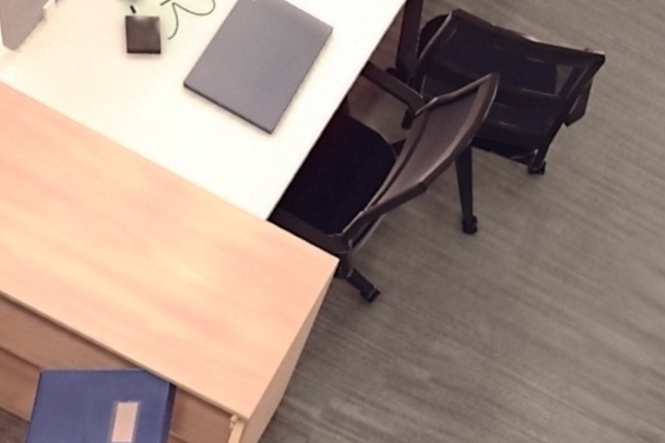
how wide the grey closed laptop at (258,64) is, in feet?
Answer: 0.8 ft
please estimate depth for the blue folder at (137,398)
[feet]
Answer: 7.5 ft
